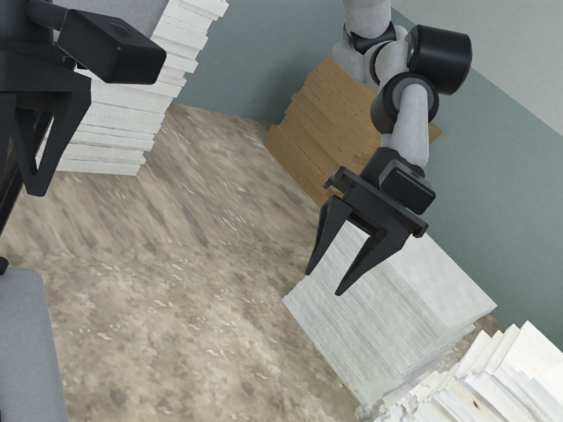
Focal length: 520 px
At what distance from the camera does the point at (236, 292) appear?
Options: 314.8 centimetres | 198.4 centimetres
198.4 centimetres
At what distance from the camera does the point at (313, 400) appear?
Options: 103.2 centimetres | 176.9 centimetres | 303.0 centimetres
176.9 centimetres
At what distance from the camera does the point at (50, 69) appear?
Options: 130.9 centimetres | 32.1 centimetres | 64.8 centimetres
32.1 centimetres
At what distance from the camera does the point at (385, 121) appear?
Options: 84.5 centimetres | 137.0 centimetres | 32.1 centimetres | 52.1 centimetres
52.1 centimetres
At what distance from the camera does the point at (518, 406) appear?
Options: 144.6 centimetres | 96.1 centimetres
144.6 centimetres
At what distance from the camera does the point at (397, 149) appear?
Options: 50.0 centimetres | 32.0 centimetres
50.0 centimetres
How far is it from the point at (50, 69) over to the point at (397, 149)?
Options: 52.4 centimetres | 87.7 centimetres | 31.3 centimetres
31.3 centimetres
